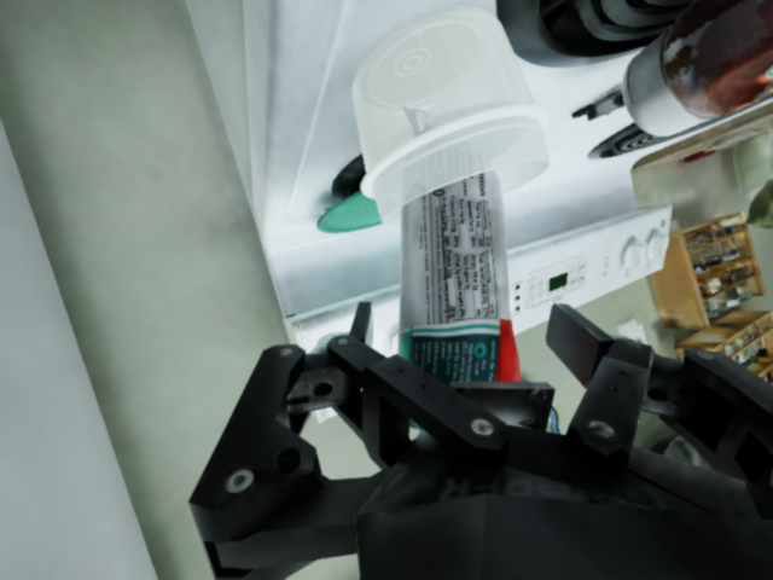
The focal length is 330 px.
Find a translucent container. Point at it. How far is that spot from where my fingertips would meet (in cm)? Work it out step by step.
Where the fingertips would meet: pixel (455, 310), depth ≈ 17.0 cm
Translucent container: pixel (442, 131), depth ≈ 12.0 cm
Ahead = object depth - fingertip depth = 12.0 - 17.0 = -5.0 cm
Right of the fingertips ≈ -1.5 cm
Down from the fingertips ≈ -6.9 cm
Total distance = sqrt(ahead^2 + right^2 + down^2) = sqrt((-5.0)^2 + (-1.5)^2 + (-6.9)^2) = 8.7 cm
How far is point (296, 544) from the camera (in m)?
0.06
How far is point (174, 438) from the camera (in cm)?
45.0
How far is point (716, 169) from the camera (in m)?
1.00
